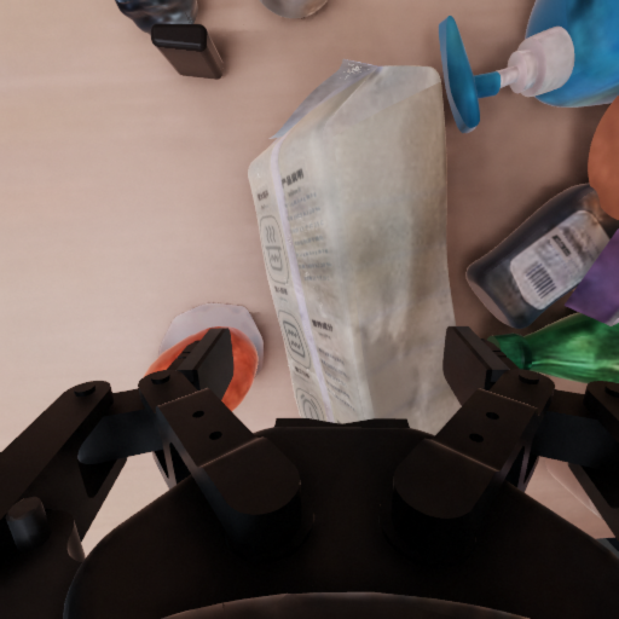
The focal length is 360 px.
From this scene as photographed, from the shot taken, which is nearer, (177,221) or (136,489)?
(177,221)

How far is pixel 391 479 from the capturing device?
6.7 centimetres

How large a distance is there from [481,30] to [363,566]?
328 millimetres

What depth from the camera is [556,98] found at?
24.1cm

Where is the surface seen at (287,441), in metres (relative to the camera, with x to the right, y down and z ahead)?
(-0.005, 0.028, 0.078)

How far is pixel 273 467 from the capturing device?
0.194ft

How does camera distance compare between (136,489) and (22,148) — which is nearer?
(22,148)

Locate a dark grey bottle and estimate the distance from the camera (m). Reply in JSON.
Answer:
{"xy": [567, 218], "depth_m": 0.247}

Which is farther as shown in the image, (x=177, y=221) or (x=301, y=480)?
(x=177, y=221)

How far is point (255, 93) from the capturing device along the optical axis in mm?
261

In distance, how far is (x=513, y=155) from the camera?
0.902 feet

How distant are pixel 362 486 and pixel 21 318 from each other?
340 millimetres

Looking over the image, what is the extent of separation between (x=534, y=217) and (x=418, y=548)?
279mm

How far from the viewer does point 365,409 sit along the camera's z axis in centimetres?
19.0

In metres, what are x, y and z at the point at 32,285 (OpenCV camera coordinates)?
(-0.223, -0.019, 0.291)

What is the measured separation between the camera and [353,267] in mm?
175

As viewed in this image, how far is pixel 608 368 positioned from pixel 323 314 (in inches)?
8.56

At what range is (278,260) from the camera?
227 mm
